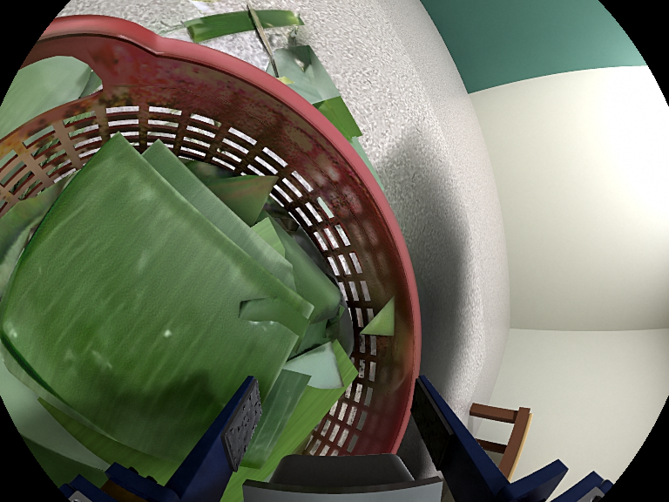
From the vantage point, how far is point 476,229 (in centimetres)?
121.5

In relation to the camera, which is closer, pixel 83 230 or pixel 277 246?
pixel 83 230

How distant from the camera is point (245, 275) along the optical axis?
172mm

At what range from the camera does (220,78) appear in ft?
0.368

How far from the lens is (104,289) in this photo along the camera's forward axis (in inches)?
4.10

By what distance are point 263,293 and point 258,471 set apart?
17.3 cm

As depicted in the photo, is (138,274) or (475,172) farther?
(475,172)

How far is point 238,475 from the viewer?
14.6cm

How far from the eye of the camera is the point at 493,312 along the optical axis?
5.161 feet

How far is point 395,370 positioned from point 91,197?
304 mm

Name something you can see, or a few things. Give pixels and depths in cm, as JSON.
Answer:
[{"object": "green leaf strip", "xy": [236, 18], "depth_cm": 31.0}, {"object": "red plastic basket", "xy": [123, 69], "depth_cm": 7.4}]

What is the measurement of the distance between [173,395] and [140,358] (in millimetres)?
34

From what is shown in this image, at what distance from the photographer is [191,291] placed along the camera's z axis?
14.5cm

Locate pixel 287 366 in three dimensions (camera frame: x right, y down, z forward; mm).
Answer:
(-39, 96, 190)

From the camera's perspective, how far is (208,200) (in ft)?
0.515

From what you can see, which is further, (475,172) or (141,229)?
(475,172)

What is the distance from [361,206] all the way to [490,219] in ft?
5.715

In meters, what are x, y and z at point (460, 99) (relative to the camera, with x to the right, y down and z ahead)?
(0.848, -1.018, 1.330)
